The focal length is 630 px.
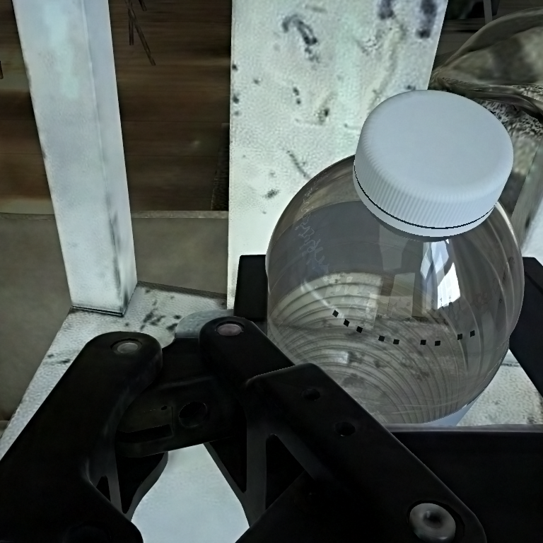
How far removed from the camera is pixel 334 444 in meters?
0.083

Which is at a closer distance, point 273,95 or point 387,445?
point 387,445

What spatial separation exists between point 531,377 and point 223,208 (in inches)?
54.63

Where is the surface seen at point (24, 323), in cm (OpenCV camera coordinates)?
(-22.9, 4.8, 58.9)

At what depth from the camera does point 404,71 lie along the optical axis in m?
0.266

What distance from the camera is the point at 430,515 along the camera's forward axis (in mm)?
72

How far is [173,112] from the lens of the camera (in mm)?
1901

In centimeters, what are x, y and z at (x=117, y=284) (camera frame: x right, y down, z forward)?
(-8.5, 0.7, 35.1)

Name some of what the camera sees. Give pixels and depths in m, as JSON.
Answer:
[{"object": "grey patterned blanket", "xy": [500, 33], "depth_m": 0.504}]

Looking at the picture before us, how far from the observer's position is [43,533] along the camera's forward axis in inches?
2.95

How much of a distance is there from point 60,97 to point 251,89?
8.4cm

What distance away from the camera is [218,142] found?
69.64 inches

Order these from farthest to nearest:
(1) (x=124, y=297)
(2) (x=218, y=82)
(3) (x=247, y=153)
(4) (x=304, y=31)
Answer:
(2) (x=218, y=82) → (1) (x=124, y=297) → (3) (x=247, y=153) → (4) (x=304, y=31)

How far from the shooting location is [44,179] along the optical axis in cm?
163.5

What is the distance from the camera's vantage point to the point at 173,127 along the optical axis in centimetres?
183.4

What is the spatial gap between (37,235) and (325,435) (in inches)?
21.38

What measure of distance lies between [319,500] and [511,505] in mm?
25
